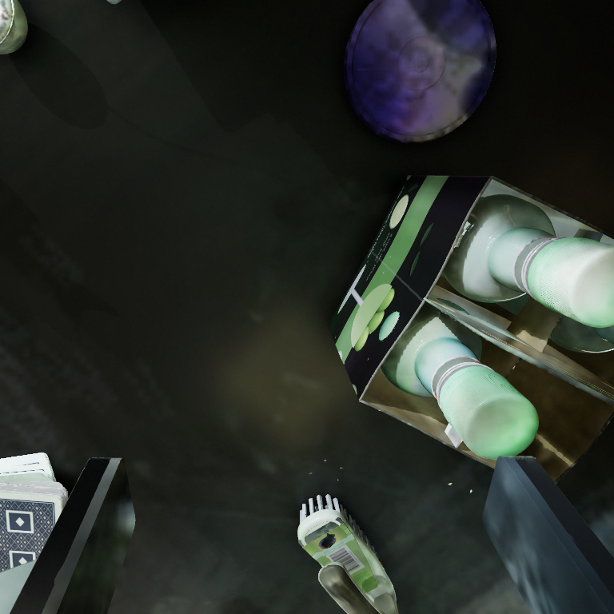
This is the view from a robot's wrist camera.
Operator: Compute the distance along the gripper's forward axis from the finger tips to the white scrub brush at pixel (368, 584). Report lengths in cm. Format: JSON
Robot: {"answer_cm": 14.0}
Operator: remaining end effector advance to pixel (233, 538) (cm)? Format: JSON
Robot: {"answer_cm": 17.0}
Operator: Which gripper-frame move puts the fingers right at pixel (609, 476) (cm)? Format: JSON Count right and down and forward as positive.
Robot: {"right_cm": 25.8, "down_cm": 17.9, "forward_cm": 17.7}
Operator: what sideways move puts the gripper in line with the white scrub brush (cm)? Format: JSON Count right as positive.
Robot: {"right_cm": 6.8}
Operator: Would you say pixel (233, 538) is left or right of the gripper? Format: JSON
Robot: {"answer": "left"}
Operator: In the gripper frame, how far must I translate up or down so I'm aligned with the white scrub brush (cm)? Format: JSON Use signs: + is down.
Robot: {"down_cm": 25.3}
